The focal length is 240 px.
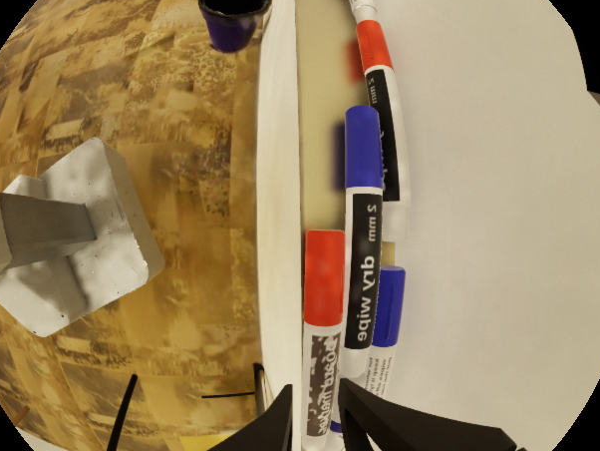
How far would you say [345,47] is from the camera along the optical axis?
118mm

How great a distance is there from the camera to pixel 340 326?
0.325ft

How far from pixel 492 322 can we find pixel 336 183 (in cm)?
9.6

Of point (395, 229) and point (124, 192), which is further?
point (124, 192)

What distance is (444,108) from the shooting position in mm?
85

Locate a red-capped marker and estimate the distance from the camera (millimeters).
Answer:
[318,399], 95 millimeters

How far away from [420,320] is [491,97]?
0.11 m

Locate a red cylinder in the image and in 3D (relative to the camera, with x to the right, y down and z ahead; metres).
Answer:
(330, 297), at (0.013, 0.030, 0.094)

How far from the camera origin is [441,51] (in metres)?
0.08

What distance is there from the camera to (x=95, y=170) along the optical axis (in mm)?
507

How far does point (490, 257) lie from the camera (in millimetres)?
69

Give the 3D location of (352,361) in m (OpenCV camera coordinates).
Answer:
(0.027, 0.068, 0.103)

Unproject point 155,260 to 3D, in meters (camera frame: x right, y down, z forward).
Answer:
(-0.463, 0.114, 0.655)

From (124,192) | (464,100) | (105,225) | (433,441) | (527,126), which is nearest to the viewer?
(433,441)

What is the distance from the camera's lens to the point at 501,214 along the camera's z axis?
0.211 ft

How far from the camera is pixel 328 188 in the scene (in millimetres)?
114

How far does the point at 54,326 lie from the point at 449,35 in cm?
91.7

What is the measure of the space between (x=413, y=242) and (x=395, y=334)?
0.05 meters
